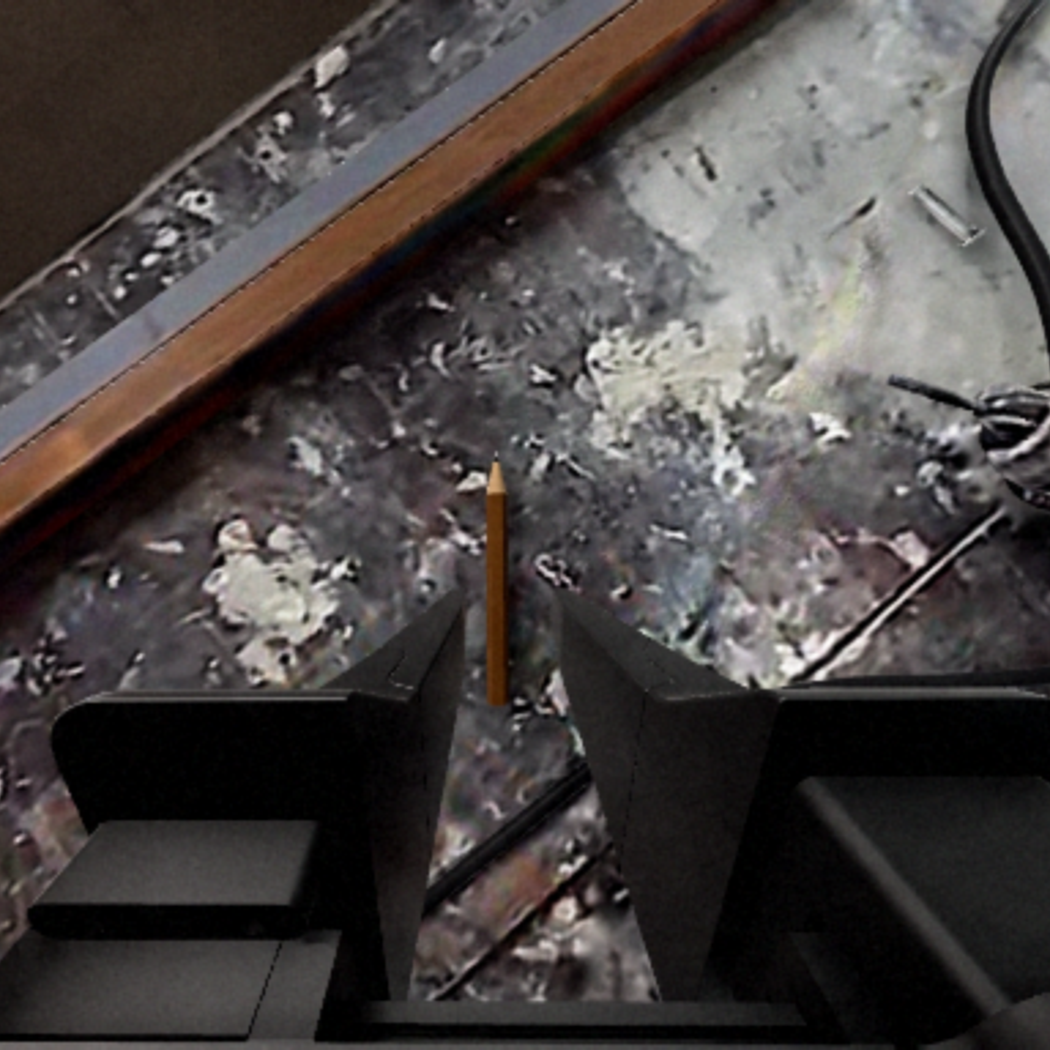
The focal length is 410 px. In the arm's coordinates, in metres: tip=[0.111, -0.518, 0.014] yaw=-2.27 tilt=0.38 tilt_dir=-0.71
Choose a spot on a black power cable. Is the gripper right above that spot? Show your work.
Black power cable: pixel (1021, 244)
Spot straight below the gripper: (503, 597)
Gap right in the picture ≈ 0.174 m
Gap up in the picture ≈ 0.116 m
Picture right, in the arm's axes = (cos(yaw), sin(yaw)) = (cos(-2.27), sin(-2.27)) = (-0.644, -0.765)
Picture up, in the arm's axes = (-sin(yaw), cos(yaw)) = (0.765, -0.644)
Move = gap right * picture right + gap up * picture up = 0.174 * (-0.644, -0.765) + 0.116 * (0.765, -0.644) = (-0.023, -0.208) m
New position = tip + move = (0.111, -0.518) + (-0.023, -0.208) = (0.088, -0.726) m
Length of the move = sqrt((-0.023)^2 + (-0.208)^2) = 0.209 m
Lined up (within 0.02 m)? 0.209 >= 0.02, so no
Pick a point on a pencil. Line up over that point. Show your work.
Pencil: pixel (496, 682)
Spot straight below the gripper: (503, 597)
Gap right in the picture ≈ -0.003 m
Gap up in the picture ≈ -0.027 m
Picture right, in the arm's axes = (cos(yaw), sin(yaw)) = (cos(-2.27), sin(-2.27)) = (-0.644, -0.765)
Picture up, in the arm's axes = (-sin(yaw), cos(yaw)) = (0.765, -0.644)
Move = gap right * picture right + gap up * picture up = -0.003 * (-0.644, -0.765) + (-0.027) * (0.765, -0.644) = (-0.019, 0.020) m
New position = tip + move = (0.111, -0.518) + (-0.019, 0.020) = (0.092, -0.498) m
Length of the move = sqrt((-0.019)^2 + 0.020^2) = 0.028 m
Already lined up (within 0.02 m)? 0.028 >= 0.02, so no
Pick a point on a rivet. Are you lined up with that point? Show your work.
Rivet: pixel (936, 206)
Spot straight below the gripper: (503, 597)
Gap right in the picture ≈ 0.156 m
Gap up in the picture ≈ 0.138 m
Picture right, in the arm's axes = (cos(yaw), sin(yaw)) = (cos(-2.27), sin(-2.27)) = (-0.644, -0.765)
Picture up, in the arm's axes = (-sin(yaw), cos(yaw)) = (0.765, -0.644)
Move = gap right * picture right + gap up * picture up = 0.156 * (-0.644, -0.765) + 0.138 * (0.765, -0.644) = (0.005, -0.208) m
New position = tip + move = (0.111, -0.518) + (0.005, -0.208) = (0.116, -0.726) m
Length of the move = sqrt(0.005^2 + (-0.208)^2) = 0.208 m
Lined up (within 0.02 m)? 0.208 >= 0.02, so no
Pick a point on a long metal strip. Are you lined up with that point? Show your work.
Long metal strip: pixel (447, 179)
Spot straight below the gripper: (503, 597)
Gap right in the picture ≈ -0.017 m
Gap up in the picture ≈ 0.136 m
Picture right, in the arm's axes = (cos(yaw), sin(yaw)) = (cos(-2.27), sin(-2.27)) = (-0.644, -0.765)
Picture up, in the arm's axes = (-sin(yaw), cos(yaw)) = (0.765, -0.644)
Move = gap right * picture right + gap up * picture up = -0.017 * (-0.644, -0.765) + 0.136 * (0.765, -0.644) = (0.115, -0.075) m
New position = tip + move = (0.111, -0.518) + (0.115, -0.075) = (0.226, -0.593) m
Length of the move = sqrt(0.115^2 + (-0.075)^2) = 0.137 m
Lined up (within 0.02 m)? 0.137 >= 0.02, so no
